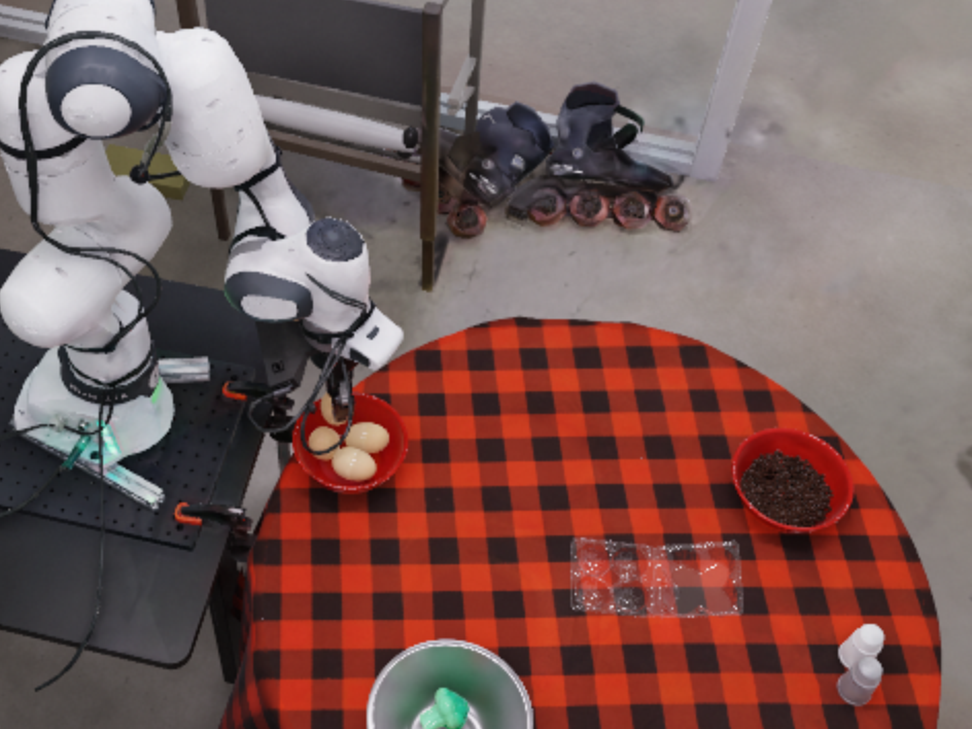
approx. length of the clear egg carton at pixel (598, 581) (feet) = 0.7
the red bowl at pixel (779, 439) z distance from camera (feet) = 6.2
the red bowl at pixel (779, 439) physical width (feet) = 0.5
